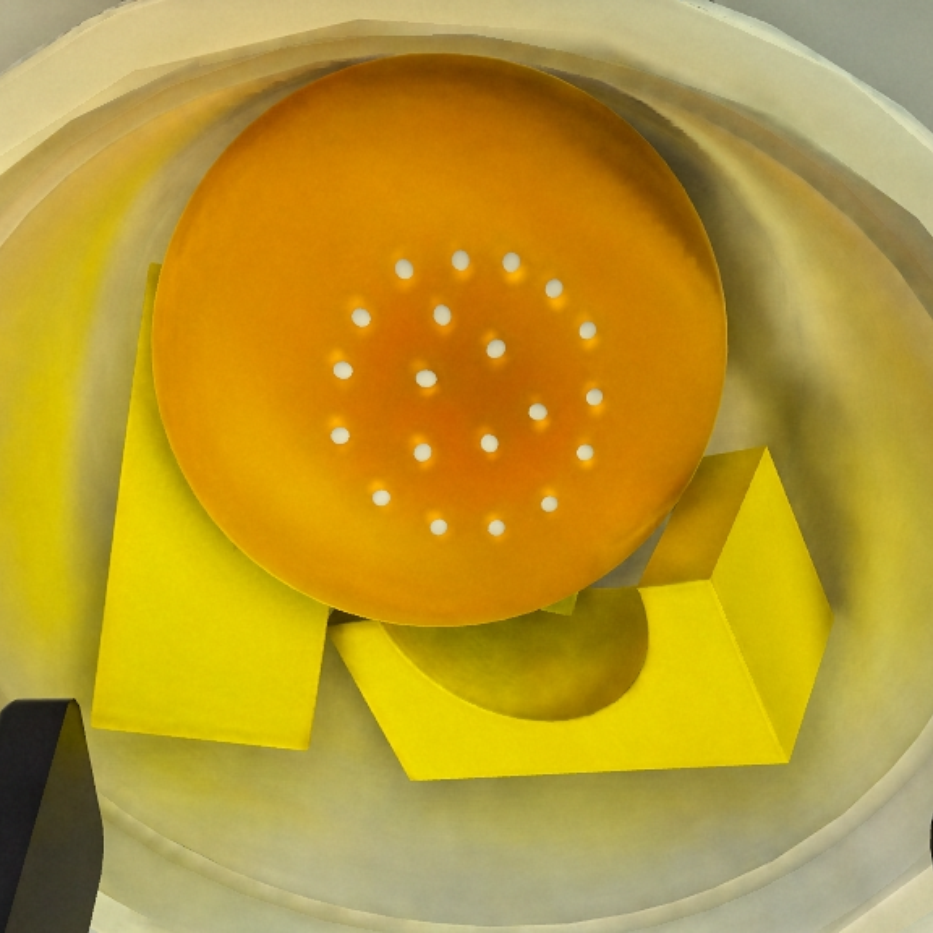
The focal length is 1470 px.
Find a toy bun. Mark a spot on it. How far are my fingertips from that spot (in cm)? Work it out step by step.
Where the fingertips would meet: at (520, 694), depth ≈ 14.3 cm
Toy bun: at (394, 272), depth ≈ 17.3 cm
Ahead = object depth − fingertip depth = 17.3 − 14.3 = 3.0 cm
Right of the fingertips ≈ -1.3 cm
Down from the fingertips ≈ -4.5 cm
Distance = √(ahead² + right² + down²) = √(3.0² + (-1.3)² + (-4.5)²) = 5.6 cm
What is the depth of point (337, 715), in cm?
23.7
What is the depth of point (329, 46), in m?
0.146
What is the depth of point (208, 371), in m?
0.178
